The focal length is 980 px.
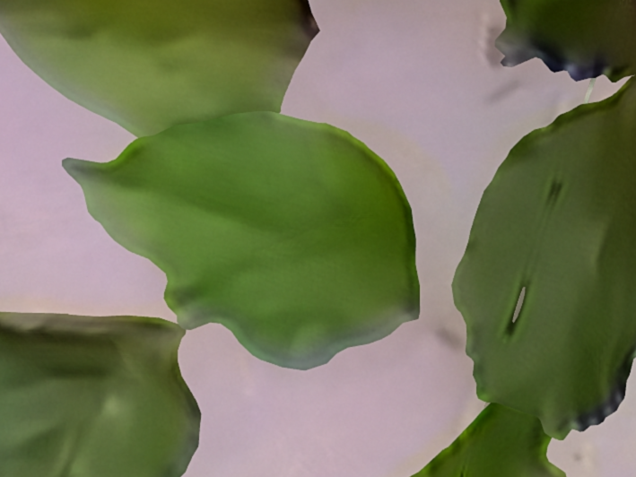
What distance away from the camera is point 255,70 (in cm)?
22.4

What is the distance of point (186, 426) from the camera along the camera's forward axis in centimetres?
21.8

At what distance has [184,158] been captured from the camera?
0.23m

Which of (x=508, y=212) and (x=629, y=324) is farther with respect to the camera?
(x=508, y=212)

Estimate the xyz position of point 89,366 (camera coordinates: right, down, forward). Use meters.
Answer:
(-0.050, 0.028, 0.215)

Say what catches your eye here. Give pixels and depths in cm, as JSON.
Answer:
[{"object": "bright green leaf", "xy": [266, 204], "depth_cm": 23.4}]

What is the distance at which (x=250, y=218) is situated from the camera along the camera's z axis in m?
0.23

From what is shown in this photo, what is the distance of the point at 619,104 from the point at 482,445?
0.08 m

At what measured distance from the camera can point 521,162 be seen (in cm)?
22.9

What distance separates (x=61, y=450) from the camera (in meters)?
0.22

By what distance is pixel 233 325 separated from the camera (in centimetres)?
22.0

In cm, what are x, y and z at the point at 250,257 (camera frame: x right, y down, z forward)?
(-1.6, 0.4, 22.7)

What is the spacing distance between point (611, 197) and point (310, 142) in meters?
0.07

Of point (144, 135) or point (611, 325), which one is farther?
point (144, 135)

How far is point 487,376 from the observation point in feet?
0.71

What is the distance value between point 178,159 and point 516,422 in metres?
0.10

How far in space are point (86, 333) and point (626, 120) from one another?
12.3 cm
